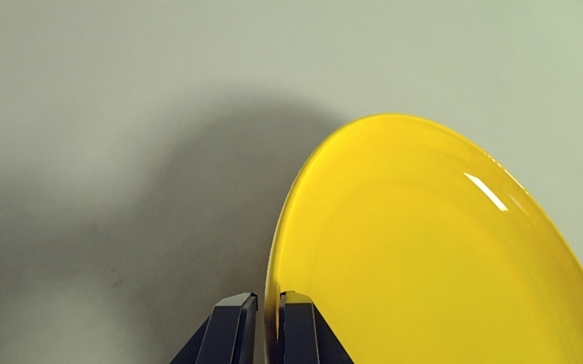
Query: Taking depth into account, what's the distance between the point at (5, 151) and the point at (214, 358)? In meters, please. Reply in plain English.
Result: The 3D distance between the point at (5, 151) and the point at (214, 358) comes to 0.126 meters.
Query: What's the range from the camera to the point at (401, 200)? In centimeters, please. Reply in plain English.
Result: Relative to the camera, the point at (401, 200) sits at a depth of 19.1 centimeters.
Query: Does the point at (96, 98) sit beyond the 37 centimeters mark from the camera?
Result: no
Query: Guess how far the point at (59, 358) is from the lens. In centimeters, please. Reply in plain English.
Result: The point at (59, 358) appears at a camera distance of 13.8 centimeters.
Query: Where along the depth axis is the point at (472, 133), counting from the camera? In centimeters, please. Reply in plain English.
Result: The point at (472, 133) lies at roughly 34.9 centimeters from the camera.
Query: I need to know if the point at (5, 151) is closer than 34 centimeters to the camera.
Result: yes
